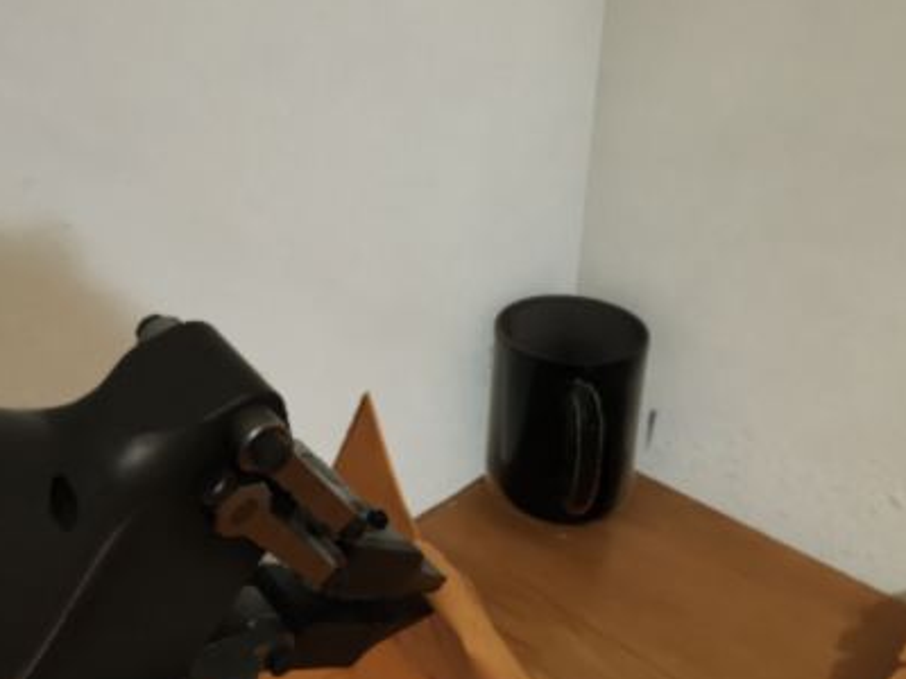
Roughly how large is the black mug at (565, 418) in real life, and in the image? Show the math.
True size ≈ 12.8 cm
Opposite edges: (558, 524), (574, 296)
Size in pixels = √((574 - 558)² + (524 - 296)²) = 229 px
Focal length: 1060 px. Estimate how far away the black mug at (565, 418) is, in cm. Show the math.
Depth = focal length × true size / size in pixels = 1060 × 12.8 / 229 = 59.2 cm
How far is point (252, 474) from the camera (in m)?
0.185
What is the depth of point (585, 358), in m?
0.622
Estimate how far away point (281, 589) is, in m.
0.234
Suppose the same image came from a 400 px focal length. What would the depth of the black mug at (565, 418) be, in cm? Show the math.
Depth = focal length × true size / size in pixels = 400 × 12.8 / 229 = 22.4 cm
